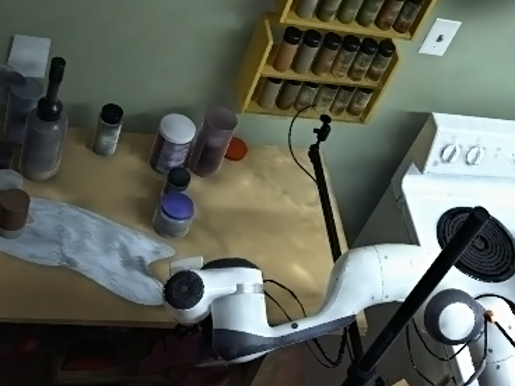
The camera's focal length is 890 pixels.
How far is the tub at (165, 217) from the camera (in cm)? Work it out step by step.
Real size ~ 10.8 cm
Opposite edges: (165, 237), (182, 193)
Size in the image = sqrt((182 - 165)**2 + (237 - 193)**2) = 47 px
Depth = focal length * real size / size in the image = 890 * 10.8 / 47 = 204.5 cm
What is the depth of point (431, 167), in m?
2.314
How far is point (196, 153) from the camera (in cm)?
212.9
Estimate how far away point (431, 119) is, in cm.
228.9
